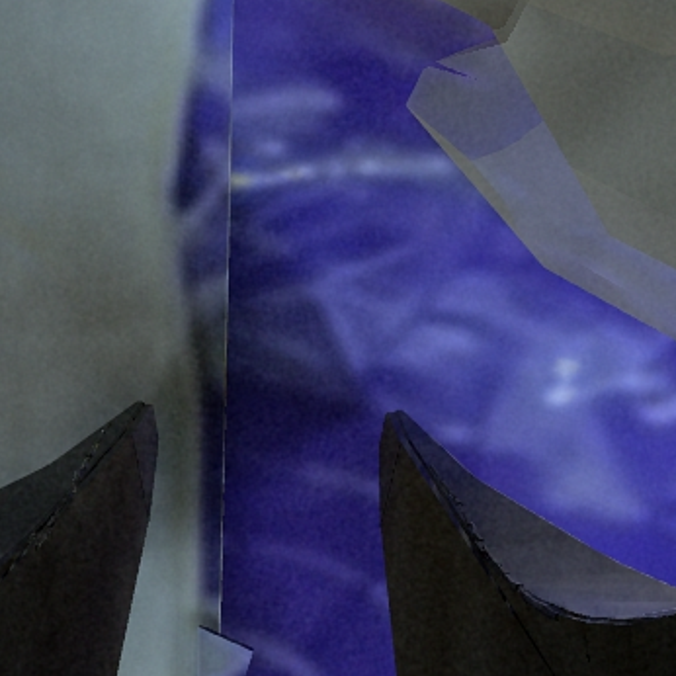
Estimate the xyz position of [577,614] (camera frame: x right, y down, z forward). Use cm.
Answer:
(1.6, 1.9, 6.2)

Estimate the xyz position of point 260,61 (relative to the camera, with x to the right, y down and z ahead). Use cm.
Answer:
(-1.3, -4.5, 14.5)

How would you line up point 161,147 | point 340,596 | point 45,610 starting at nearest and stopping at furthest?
point 45,610, point 161,147, point 340,596

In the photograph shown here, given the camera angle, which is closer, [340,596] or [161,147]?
[161,147]

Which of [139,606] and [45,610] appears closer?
[45,610]

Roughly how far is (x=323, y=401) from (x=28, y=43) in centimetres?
7.7

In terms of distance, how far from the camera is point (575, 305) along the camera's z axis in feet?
0.52

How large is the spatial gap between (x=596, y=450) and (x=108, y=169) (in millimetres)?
97

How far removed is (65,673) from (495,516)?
50 mm

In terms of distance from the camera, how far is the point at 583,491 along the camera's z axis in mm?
162

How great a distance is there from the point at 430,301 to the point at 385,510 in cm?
3.8

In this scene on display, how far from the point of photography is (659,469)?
6.30 inches

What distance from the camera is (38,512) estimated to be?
9.2 cm

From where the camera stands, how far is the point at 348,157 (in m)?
0.15

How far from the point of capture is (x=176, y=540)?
15.4 cm

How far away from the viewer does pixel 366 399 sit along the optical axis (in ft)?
0.53

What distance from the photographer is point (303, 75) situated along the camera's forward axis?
144 mm

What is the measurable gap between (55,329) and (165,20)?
0.175ft

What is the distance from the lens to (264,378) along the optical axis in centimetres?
16.0

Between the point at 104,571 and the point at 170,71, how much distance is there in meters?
0.08

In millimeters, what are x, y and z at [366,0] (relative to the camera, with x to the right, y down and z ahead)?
(4, -53, 141)

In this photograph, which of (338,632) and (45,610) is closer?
(45,610)

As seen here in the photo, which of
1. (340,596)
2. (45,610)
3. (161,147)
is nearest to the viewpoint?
(45,610)
